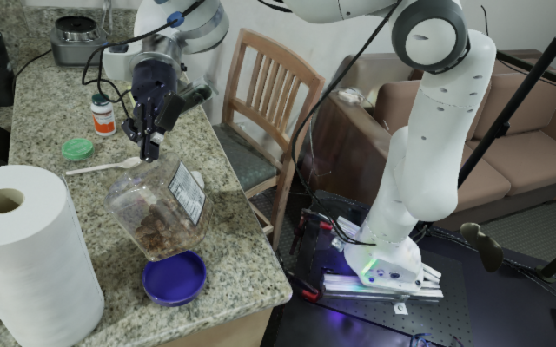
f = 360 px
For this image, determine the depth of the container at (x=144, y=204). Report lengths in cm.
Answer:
Close to 55.9 cm.
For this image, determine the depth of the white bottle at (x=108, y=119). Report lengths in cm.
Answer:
Close to 93.6 cm.
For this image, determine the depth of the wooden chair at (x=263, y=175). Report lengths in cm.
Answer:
Close to 149.2 cm.
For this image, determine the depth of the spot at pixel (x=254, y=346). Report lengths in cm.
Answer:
Close to 92.2 cm.
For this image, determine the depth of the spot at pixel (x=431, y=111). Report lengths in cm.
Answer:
Close to 65.5 cm.
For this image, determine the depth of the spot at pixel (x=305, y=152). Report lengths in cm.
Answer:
Close to 222.6 cm.
